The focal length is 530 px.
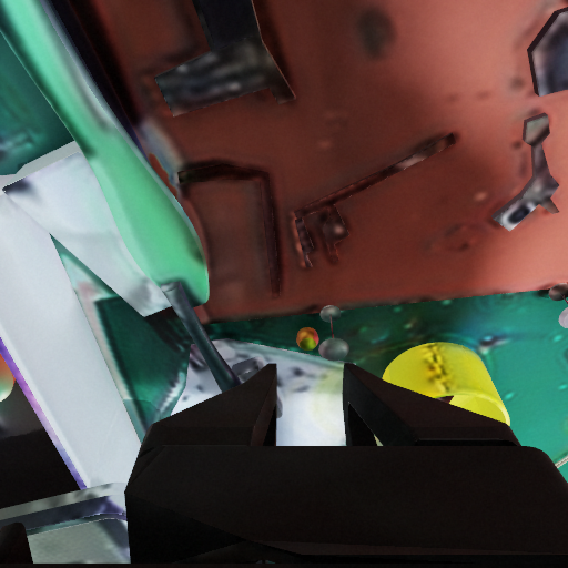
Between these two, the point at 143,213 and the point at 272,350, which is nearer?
the point at 143,213

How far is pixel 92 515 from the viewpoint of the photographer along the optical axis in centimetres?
16.3

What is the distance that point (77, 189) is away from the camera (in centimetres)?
13.8

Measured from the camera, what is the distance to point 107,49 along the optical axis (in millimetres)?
128

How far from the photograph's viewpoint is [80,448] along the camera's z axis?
0.171m

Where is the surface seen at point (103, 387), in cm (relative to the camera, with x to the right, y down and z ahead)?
(-6.6, 3.8, 19.3)

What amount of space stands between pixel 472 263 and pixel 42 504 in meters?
0.160

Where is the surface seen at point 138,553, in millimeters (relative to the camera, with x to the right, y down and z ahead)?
(-23, 43, 85)

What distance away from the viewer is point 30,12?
4.36 inches

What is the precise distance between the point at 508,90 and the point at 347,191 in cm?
4.7

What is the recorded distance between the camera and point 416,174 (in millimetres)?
147

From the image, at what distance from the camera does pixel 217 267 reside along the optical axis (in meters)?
0.165

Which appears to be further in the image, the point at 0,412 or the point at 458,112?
the point at 0,412

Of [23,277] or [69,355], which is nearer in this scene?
[23,277]

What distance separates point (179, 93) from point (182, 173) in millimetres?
22

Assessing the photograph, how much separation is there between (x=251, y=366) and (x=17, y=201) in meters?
0.091

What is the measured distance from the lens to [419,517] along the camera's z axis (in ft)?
0.252
